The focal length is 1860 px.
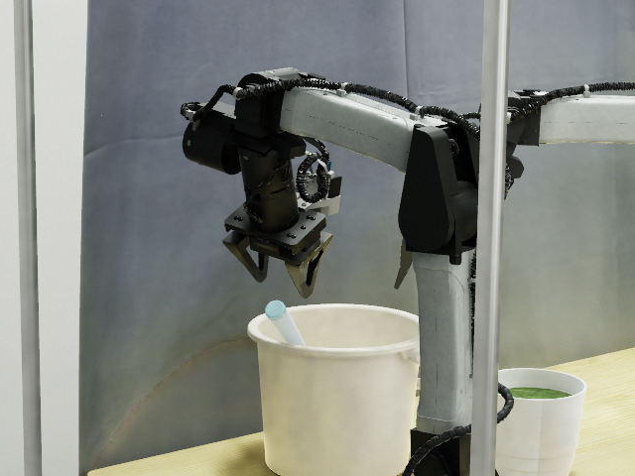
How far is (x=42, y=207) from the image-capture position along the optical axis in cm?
391.8

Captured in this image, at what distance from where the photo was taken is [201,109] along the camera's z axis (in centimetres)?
207.6

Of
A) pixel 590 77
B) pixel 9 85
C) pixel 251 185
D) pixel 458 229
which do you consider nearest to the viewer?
pixel 458 229

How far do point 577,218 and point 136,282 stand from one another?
75.6 centimetres

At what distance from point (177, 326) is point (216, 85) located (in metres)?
0.309

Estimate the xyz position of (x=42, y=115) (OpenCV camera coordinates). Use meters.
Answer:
(-0.573, -0.255, 3.879)

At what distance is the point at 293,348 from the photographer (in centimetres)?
219.1

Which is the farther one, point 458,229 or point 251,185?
point 251,185

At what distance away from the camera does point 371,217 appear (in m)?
2.515

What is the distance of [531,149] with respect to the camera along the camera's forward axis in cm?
267.7

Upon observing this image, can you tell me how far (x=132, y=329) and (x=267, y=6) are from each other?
446 mm

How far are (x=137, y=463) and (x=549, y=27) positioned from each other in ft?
2.867

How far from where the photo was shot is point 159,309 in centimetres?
234.1

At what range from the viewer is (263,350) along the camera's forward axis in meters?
2.250

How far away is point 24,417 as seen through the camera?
2.288 metres

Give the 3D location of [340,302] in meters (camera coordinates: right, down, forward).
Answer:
(0.031, 0.088, 2.507)

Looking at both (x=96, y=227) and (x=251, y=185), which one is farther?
(x=96, y=227)
